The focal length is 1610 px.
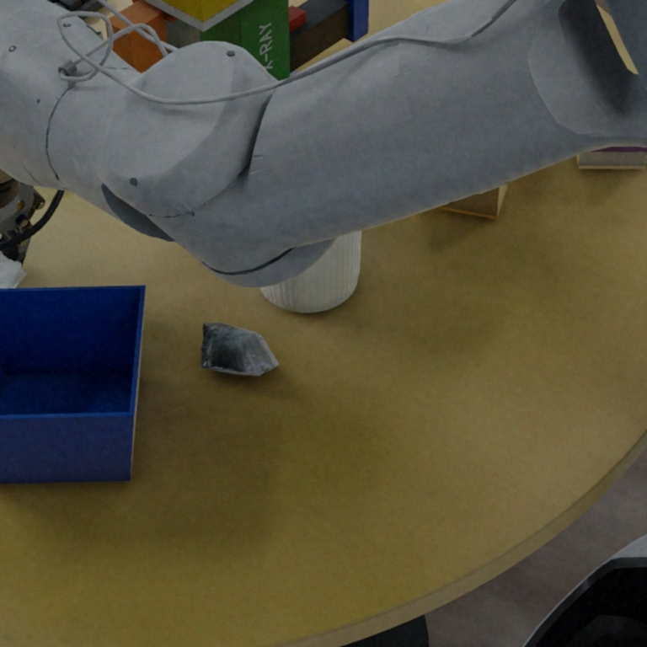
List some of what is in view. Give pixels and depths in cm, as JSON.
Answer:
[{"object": "blue rectangular block", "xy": [362, 18], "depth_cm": 144.0}, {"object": "grey pointed stone", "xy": [255, 360], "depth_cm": 121.9}]

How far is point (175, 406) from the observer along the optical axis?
121.8 cm

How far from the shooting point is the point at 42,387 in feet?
4.019

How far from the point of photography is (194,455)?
3.881 feet

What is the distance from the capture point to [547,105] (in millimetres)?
727

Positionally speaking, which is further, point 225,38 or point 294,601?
point 225,38

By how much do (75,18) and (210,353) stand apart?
0.321 metres

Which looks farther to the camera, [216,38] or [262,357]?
[216,38]

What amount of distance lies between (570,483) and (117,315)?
0.356 meters

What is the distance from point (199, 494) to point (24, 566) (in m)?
0.133

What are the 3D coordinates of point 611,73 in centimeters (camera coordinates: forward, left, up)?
(76.4, -13.7, 11.9)

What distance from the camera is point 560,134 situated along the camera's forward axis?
738 millimetres

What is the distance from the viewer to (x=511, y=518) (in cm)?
113.7

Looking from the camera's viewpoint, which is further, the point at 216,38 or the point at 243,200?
the point at 216,38

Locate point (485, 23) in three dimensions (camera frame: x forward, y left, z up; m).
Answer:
(0.726, -0.073, 0.136)

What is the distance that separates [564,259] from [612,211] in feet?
0.249

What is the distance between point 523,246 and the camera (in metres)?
1.339

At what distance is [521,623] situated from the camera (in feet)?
6.431
